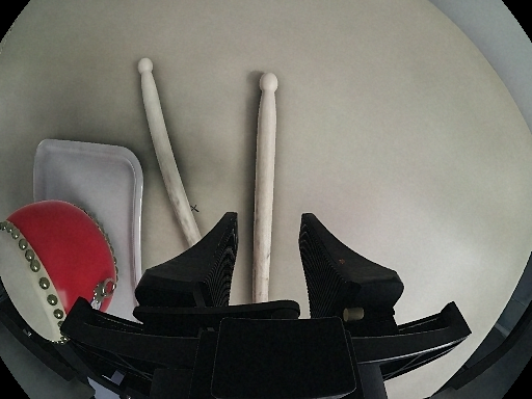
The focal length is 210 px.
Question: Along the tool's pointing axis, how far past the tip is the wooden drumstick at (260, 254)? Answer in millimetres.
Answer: About 27 mm along the axis.

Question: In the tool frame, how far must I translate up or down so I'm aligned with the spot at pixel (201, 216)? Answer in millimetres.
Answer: It's 25 mm down in the gripper's frame.

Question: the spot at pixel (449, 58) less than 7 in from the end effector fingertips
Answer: no

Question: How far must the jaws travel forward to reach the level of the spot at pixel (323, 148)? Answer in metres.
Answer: It's 0.071 m.

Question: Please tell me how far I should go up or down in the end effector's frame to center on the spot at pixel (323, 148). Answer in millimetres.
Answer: It's 31 mm up in the gripper's frame.

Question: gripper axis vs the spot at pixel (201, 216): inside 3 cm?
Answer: no

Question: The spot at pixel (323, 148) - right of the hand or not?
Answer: yes

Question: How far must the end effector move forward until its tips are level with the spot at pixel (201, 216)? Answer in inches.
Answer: Approximately 1.9 in.

